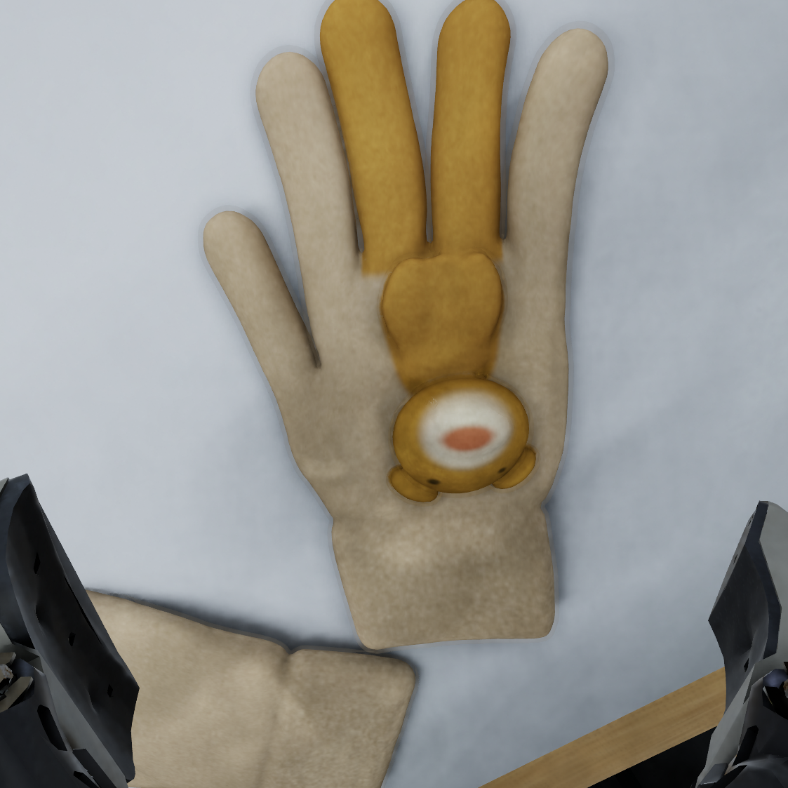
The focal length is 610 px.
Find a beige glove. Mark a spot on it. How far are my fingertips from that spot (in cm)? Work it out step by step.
Where the fingertips would meet: pixel (401, 475), depth ≈ 13.1 cm
Beige glove: pixel (476, 269), depth ≈ 16.6 cm
Forward = object depth − fingertip depth = 16.6 − 13.1 = 3.5 cm
Right of the fingertips ≈ 2.2 cm
Down from the fingertips ≈ -5.4 cm
Straight-line distance = √(forward² + right² + down²) = √(3.5² + 2.2² + (-5.4)²) = 6.8 cm
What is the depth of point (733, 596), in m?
0.103
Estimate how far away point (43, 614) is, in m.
0.095
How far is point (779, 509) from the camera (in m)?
0.105
